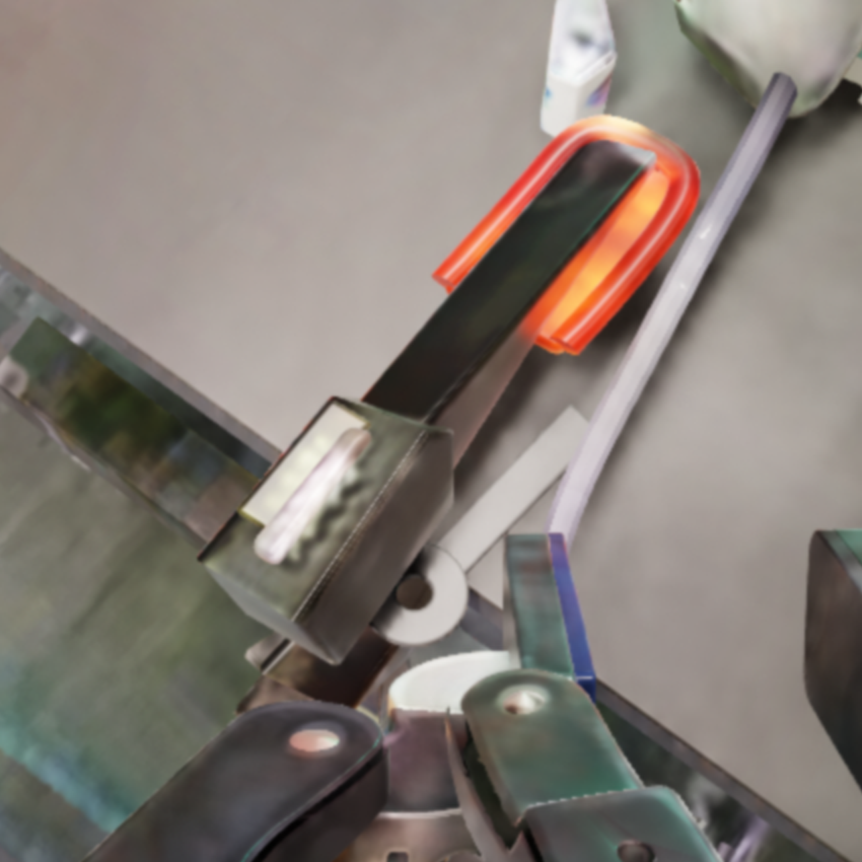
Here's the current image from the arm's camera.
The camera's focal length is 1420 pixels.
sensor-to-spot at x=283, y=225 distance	268 millimeters
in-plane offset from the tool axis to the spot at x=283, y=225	left by 56 millimeters; up by 28 millimeters
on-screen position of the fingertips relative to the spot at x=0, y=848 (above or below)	above
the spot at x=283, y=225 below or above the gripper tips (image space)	above
